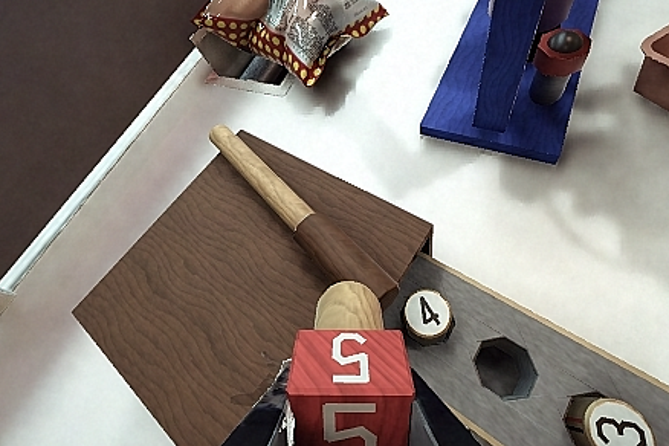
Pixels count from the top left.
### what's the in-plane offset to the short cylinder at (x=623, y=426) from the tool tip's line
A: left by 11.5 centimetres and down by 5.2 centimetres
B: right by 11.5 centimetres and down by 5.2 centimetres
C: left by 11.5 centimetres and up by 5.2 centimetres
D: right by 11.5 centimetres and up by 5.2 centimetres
B

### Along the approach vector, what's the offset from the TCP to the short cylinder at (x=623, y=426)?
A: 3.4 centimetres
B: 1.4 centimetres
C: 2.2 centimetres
A

